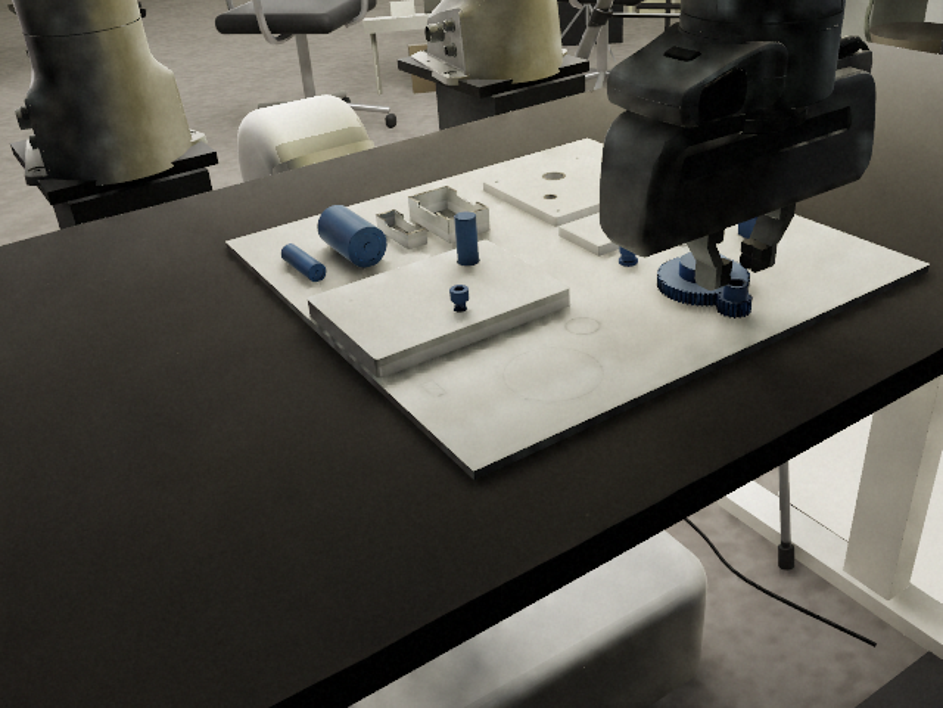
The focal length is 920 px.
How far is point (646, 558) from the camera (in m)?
1.283
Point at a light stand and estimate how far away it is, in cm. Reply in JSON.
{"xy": [789, 558], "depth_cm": 146.1}
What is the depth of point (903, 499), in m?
1.279
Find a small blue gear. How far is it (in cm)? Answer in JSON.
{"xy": [740, 307], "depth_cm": 60.0}
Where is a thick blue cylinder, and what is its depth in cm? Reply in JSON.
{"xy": [372, 248], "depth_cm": 70.3}
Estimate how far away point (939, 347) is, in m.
0.570
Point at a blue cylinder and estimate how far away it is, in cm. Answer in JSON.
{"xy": [467, 236], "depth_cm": 65.7}
